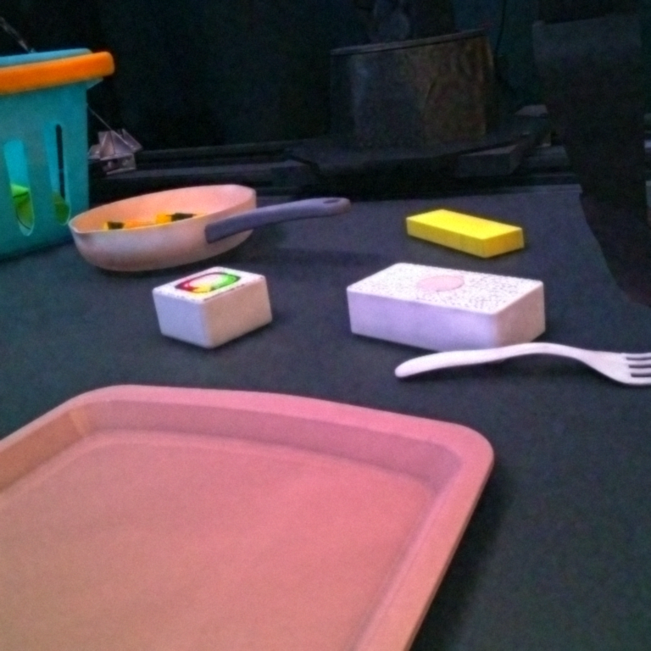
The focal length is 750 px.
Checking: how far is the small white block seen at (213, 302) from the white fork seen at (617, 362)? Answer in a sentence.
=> The Euclidean distance from the small white block seen at (213, 302) to the white fork seen at (617, 362) measures 15.9 cm.
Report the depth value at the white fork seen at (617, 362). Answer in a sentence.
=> The white fork seen at (617, 362) sits 25.0 cm from the camera.
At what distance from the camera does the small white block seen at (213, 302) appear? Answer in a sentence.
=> The small white block seen at (213, 302) lies at roughly 31.2 cm from the camera.
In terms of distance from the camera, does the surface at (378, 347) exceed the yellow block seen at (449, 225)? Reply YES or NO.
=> NO
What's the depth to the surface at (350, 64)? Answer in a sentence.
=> The range from the camera to the surface at (350, 64) is 55.7 cm.
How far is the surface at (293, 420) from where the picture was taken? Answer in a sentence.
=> Along the camera's viewing axis, the surface at (293, 420) is 22.9 cm out.
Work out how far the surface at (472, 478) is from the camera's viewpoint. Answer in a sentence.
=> In this image, the depth of the surface at (472, 478) is roughly 18.4 cm.
